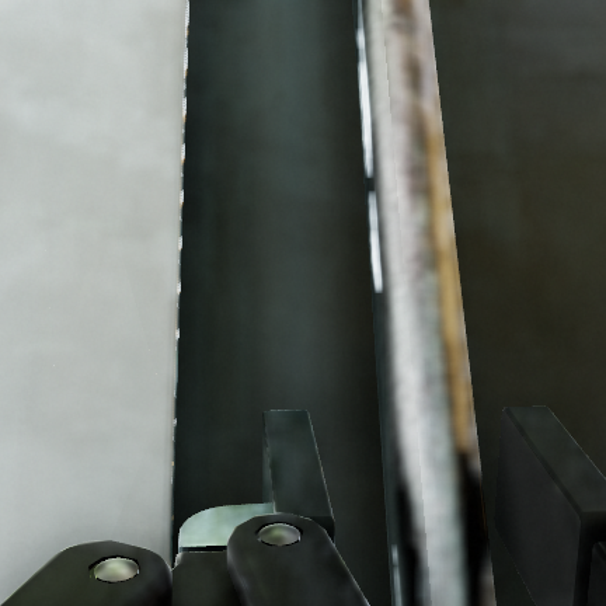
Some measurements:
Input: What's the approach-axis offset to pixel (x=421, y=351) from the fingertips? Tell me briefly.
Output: Close to 10 mm.
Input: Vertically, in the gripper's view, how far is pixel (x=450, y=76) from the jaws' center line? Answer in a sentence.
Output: It's 51 mm up.
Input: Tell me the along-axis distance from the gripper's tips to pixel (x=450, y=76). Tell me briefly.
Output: Roughly 105 mm.
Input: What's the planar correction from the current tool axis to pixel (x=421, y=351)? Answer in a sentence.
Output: It needs 5 mm to the right and 16 mm up.
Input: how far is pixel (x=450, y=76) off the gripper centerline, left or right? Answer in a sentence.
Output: It's 29 mm to the right.
